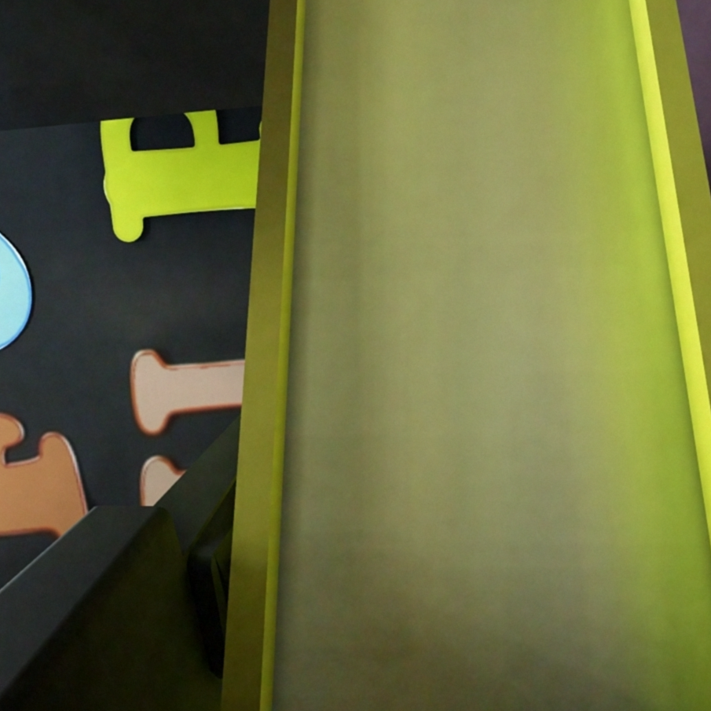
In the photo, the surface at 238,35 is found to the left of the gripper.
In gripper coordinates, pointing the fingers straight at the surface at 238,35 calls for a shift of 15.5 cm left and 15.3 cm up.
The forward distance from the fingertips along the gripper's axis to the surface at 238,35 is 38.3 cm.
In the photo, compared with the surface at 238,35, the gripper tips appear lower.
